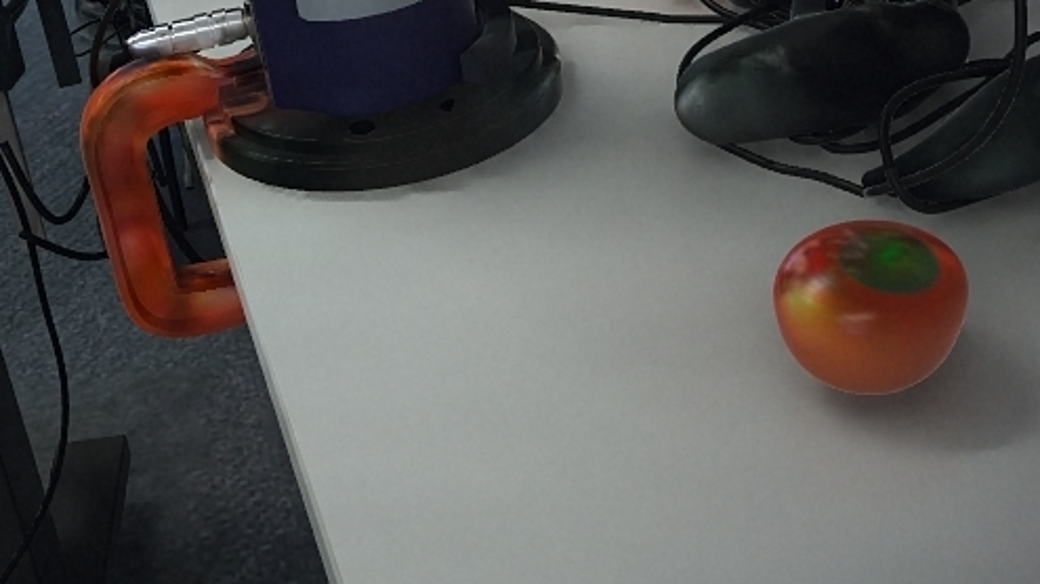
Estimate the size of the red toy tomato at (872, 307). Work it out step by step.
Real size ≈ 5.7 cm
Edges: (773, 307), (965, 307)
Apparent size = 965 - 773 = 192 px
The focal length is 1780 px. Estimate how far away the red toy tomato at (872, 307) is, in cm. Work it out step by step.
Distance = focal length × real size / apparent size = 1780 × 5.7 / 192 = 52.8 cm
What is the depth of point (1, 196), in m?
2.344
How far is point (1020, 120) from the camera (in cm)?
62.9
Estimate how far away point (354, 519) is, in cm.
55.7
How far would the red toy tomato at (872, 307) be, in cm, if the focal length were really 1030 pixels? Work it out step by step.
Distance = focal length × real size / apparent size = 1030 × 5.7 / 192 = 30.6 cm
